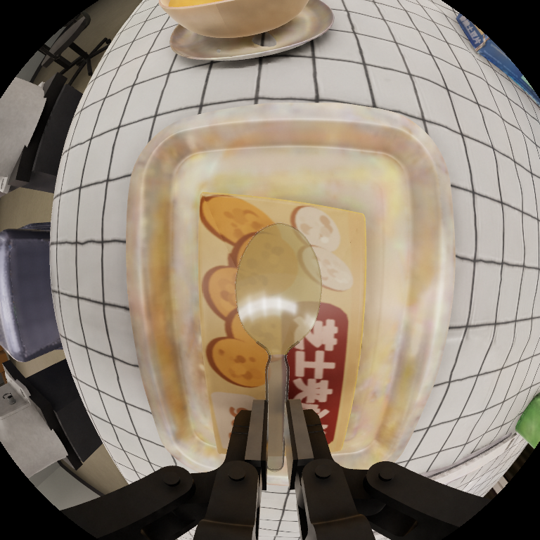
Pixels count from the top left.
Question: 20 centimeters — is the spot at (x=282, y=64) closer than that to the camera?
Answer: yes

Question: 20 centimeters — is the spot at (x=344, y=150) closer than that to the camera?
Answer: yes

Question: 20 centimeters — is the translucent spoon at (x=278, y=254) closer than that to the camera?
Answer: yes

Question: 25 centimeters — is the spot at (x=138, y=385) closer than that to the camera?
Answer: yes

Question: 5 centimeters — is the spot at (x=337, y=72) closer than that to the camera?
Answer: no

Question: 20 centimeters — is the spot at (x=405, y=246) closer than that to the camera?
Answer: yes

